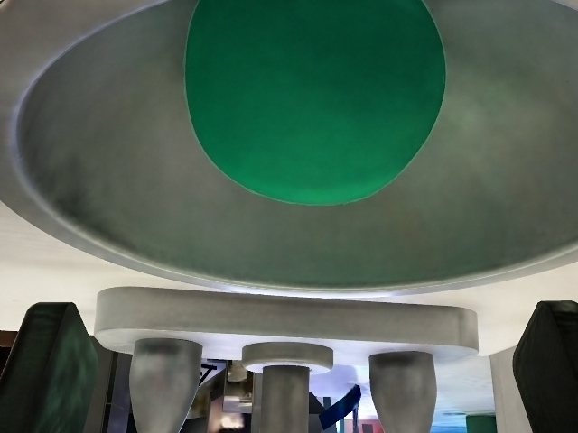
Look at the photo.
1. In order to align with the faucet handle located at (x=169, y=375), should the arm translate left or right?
Left.
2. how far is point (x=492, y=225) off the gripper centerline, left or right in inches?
Right: 2.5 inches.
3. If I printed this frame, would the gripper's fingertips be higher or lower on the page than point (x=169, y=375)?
Higher.
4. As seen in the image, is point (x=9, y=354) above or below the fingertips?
Below.
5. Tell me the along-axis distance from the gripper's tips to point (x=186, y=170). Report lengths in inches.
About 2.9 inches.
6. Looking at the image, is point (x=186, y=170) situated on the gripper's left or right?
Left.
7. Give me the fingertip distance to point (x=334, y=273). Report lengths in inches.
About 3.6 inches.
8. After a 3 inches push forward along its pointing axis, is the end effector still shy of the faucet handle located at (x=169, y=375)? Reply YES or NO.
NO.
